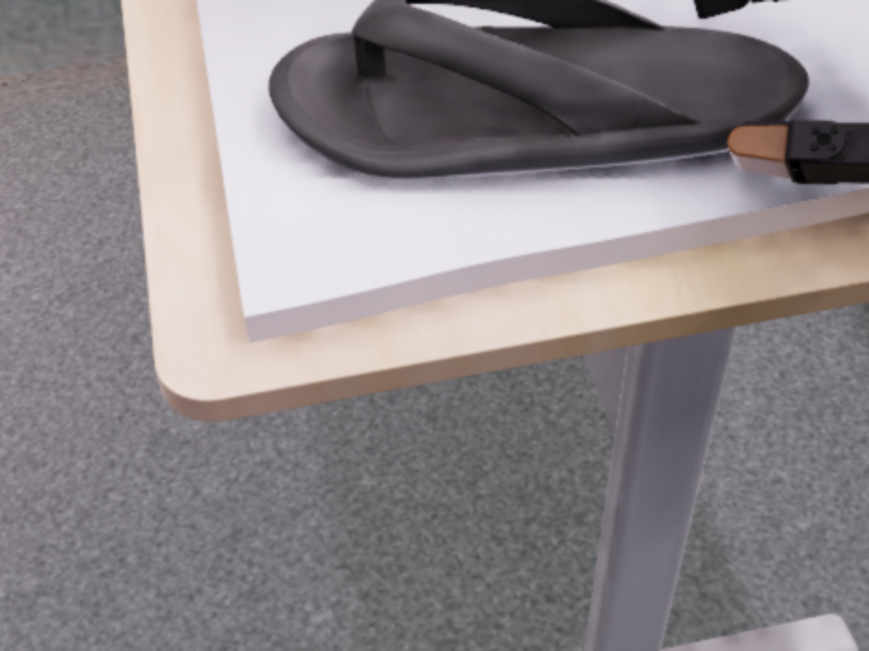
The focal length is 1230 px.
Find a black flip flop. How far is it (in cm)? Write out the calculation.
Location: (412, 106)
Edge pixels: (268, 83), (799, 62)
Size in pixels = √((799 − 268)² + (83 − 62)²) = 531 px
True size ≈ 28.5 cm
Distance from the camera = focal length × true size ÷ size in pixels = 1230 × 28.5 ÷ 531 = 66.0 cm
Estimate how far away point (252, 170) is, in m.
0.661
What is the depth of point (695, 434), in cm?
79.9
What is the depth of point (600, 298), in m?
0.612
